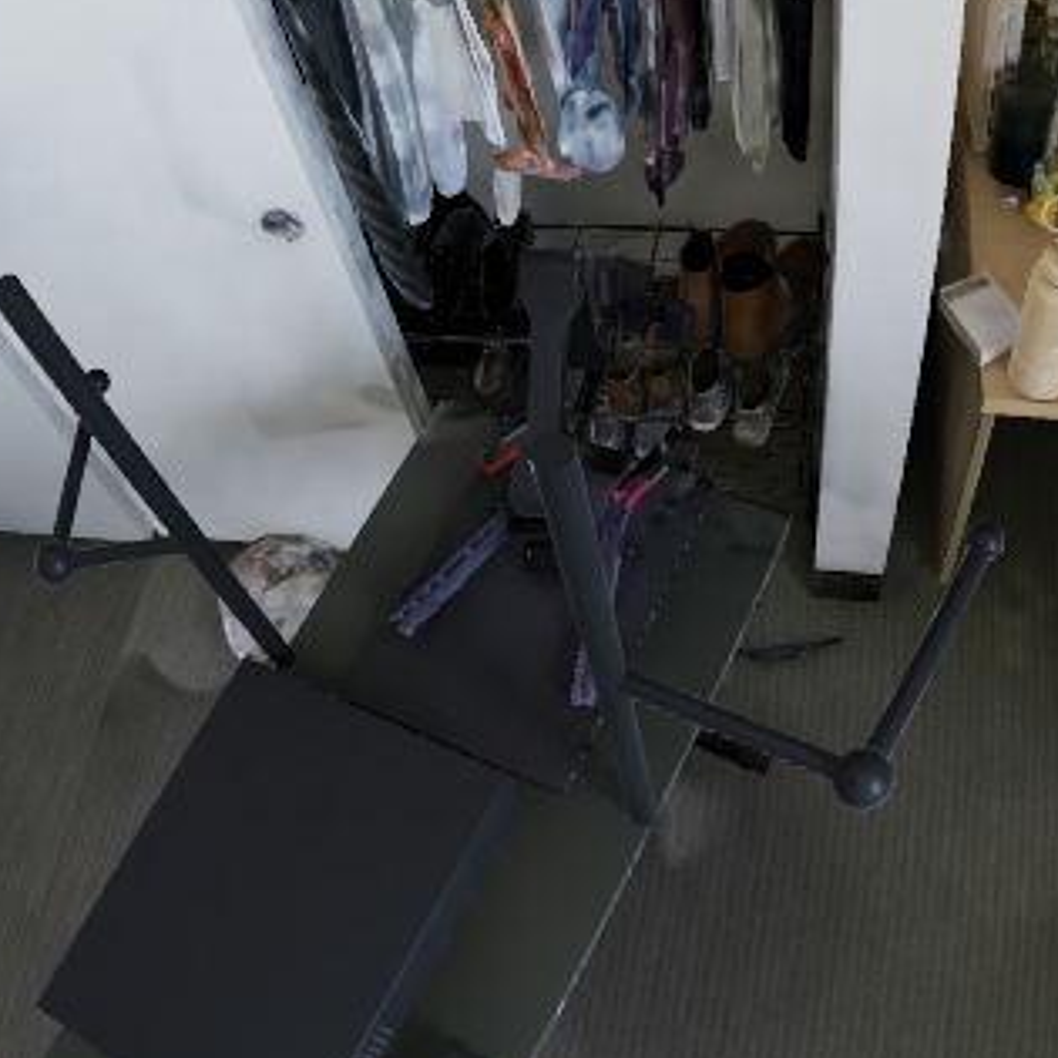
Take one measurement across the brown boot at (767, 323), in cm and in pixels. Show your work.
Actual size ≈ 17.0 cm
Endpoints: (767, 258), (767, 362)
Apparent size = 362 - 258 = 104 px
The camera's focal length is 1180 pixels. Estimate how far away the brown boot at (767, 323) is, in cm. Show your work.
Distance = focal length * actual size / apparent size = 1180 * 17.0 / 104 = 192.9 cm
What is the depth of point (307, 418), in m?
2.082
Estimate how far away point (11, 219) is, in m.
1.723
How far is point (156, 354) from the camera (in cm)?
199.0
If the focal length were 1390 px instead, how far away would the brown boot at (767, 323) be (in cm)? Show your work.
Distance = focal length * actual size / apparent size = 1390 * 17.0 / 104 = 227.2 cm
